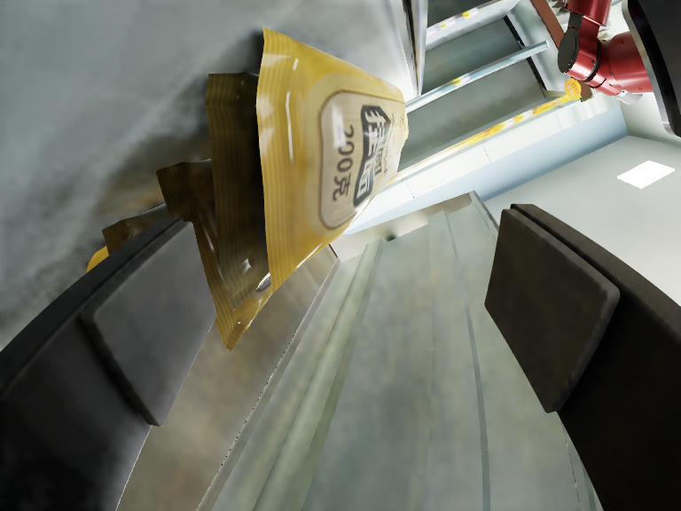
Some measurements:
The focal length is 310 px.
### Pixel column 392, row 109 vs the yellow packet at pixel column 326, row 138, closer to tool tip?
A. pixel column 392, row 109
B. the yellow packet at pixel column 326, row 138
B. the yellow packet at pixel column 326, row 138

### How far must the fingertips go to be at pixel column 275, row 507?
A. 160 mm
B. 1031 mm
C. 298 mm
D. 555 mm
C. 298 mm

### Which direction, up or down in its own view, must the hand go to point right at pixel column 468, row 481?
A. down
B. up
A. down

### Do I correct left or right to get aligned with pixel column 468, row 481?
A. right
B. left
A. right

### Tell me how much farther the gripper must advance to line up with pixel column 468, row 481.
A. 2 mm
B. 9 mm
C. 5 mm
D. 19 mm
D. 19 mm

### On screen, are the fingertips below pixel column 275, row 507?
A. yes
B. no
B. no

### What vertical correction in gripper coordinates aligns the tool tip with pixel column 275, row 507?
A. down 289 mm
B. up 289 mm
A. down 289 mm

